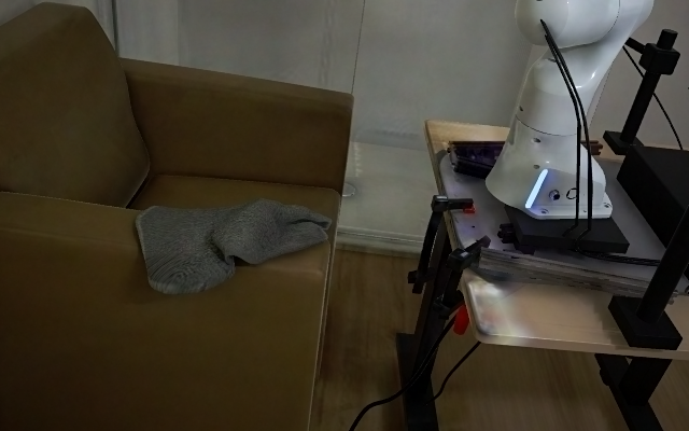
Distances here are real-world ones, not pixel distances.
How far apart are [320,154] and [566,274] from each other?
82.1 centimetres

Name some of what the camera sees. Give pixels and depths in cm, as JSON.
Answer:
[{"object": "grey cloth", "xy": [188, 258], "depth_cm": 97.4}]

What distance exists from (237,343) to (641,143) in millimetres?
1004

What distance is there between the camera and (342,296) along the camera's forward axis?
6.802 ft

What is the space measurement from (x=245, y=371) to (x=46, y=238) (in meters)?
0.410

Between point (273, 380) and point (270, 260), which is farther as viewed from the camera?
point (273, 380)

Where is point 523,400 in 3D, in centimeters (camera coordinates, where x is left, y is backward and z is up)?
(-50.7, -179.5, -52.2)

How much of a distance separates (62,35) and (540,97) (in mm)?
990

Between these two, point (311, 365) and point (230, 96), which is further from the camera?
point (230, 96)

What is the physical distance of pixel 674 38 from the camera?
1312mm

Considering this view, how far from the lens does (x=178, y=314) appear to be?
108.8 centimetres

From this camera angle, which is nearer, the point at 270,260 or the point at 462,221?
the point at 270,260

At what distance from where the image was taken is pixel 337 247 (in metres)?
2.288

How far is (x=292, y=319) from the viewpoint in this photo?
1.079m

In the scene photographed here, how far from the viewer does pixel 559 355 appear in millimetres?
1969

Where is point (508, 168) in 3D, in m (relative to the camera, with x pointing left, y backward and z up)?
(-0.283, -1.092, 0.081)

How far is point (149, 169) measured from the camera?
170.5cm

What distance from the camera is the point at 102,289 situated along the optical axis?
106.9 cm
